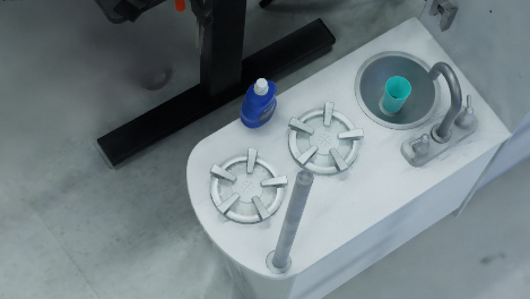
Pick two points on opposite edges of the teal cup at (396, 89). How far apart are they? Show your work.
Real span ≈ 7.3 cm
Edge pixels: (386, 110), (403, 77)
Span in the image = √((403 − 386)² + (110 − 77)²) = 37 px
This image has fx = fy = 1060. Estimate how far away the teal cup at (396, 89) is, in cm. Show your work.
Distance from the camera = focal length × real span / span in the image = 1060 × 7.3 / 37 = 209.1 cm
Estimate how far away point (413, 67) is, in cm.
203.1
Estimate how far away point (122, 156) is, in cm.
233.3
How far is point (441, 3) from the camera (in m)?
1.918
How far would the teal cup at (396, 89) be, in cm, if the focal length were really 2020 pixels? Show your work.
Distance from the camera = focal length × real span / span in the image = 2020 × 7.3 / 37 = 398.5 cm
